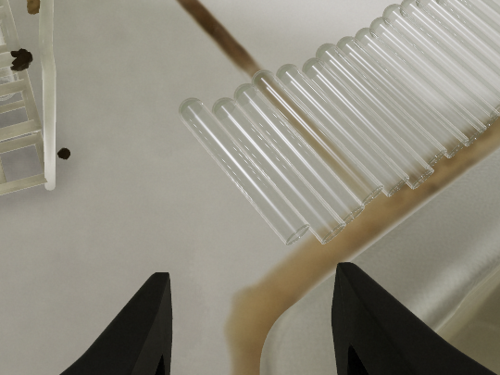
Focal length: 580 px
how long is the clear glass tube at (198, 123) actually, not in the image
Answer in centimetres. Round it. approx. 7 centimetres
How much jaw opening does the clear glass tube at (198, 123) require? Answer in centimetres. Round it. approx. 1 centimetre
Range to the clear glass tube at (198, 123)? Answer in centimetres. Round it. approx. 23 centimetres
